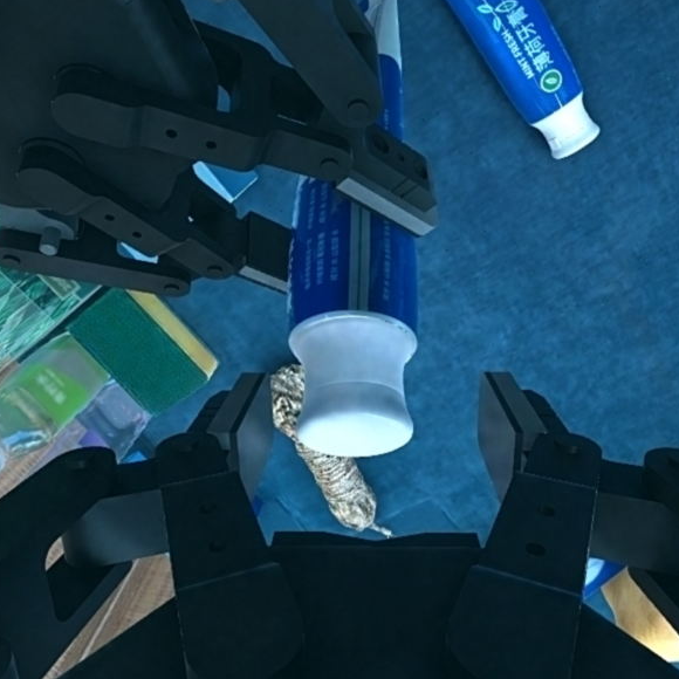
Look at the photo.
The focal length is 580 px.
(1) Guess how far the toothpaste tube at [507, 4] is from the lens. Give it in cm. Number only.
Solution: 33.6
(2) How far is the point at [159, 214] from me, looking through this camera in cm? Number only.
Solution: 16.8
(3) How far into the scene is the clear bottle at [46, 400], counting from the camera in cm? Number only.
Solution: 43.6
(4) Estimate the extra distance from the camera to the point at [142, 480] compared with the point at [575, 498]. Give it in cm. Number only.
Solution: 2.7
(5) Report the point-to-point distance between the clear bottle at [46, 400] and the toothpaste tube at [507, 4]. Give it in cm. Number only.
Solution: 41.3
